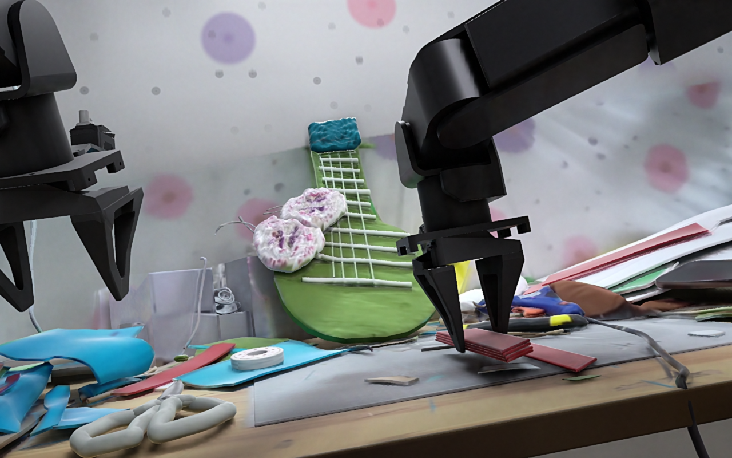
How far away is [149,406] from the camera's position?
0.381 metres

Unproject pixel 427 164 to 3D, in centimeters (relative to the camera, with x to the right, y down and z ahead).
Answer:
(5.1, -5.4, 44.6)

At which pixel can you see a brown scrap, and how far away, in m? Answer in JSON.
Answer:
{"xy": [614, 304], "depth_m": 0.613}

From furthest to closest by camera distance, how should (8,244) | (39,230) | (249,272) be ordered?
(39,230) > (249,272) > (8,244)

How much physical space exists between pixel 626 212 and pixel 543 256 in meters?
0.190

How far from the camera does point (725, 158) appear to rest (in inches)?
41.44

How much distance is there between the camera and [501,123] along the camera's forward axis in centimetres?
40.0

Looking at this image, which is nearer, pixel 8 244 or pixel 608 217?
pixel 8 244

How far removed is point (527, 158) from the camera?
977 mm

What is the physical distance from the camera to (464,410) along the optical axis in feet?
1.061

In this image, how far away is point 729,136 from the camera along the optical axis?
41.66 inches

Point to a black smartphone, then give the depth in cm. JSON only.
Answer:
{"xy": [706, 273], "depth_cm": 58.1}

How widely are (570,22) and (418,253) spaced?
431mm

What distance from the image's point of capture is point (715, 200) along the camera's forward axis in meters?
1.037

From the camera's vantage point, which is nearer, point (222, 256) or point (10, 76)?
point (10, 76)

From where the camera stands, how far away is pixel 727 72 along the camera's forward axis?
1.068 meters

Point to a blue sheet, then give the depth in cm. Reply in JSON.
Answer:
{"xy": [195, 378], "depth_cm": 51.7}

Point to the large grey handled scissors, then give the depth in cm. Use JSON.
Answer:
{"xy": [164, 410], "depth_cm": 33.7}

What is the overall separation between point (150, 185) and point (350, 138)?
12.94 inches

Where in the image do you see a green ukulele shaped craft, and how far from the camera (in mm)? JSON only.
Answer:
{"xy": [312, 258], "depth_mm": 674}

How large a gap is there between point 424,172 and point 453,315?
117 mm

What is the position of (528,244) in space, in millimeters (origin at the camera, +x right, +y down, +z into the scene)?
(289, 27, 956)
